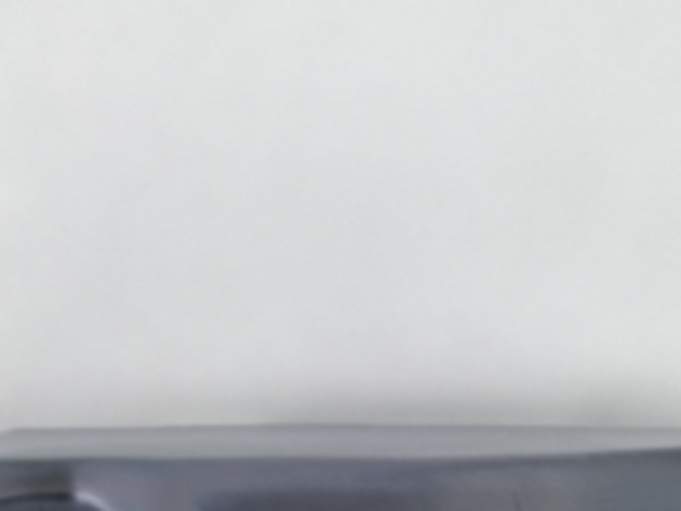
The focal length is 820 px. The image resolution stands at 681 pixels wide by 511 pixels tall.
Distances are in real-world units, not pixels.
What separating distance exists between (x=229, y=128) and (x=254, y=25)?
0.016m

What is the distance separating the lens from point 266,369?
5.12 inches

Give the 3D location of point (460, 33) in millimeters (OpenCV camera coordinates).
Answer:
(18, -33, 136)

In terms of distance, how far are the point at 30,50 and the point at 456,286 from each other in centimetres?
7.8

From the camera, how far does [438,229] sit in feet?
0.438

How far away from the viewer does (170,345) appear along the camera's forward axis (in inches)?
5.14

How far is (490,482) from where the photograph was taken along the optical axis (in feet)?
0.306

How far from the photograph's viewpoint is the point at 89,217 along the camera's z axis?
0.132 meters

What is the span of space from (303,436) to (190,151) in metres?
0.051

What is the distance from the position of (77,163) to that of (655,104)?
9.0cm

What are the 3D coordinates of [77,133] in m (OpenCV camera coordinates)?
(-0.043, -0.019, 0.133)

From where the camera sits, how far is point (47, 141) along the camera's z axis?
133mm

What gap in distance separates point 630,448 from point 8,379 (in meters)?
0.095

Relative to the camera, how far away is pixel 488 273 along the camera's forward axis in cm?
13.3

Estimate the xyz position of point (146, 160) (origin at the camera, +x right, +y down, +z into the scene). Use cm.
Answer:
(-3.2, -1.5, 13.3)

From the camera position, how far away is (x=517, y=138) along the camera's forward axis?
135 millimetres

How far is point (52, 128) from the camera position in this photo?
13.3cm
